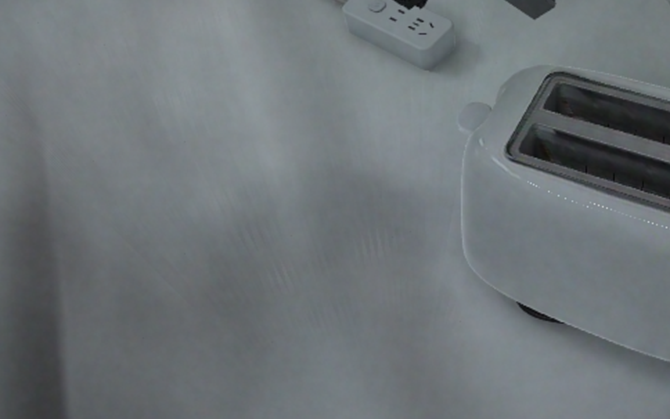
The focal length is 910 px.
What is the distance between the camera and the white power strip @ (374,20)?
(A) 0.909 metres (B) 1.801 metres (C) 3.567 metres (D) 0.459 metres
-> A
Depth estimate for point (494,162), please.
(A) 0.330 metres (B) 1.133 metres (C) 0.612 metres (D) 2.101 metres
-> C
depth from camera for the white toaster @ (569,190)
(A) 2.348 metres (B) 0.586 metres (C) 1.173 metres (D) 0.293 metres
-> B
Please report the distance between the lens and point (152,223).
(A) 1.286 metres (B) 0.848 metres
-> B
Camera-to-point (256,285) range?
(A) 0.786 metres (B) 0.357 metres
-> A
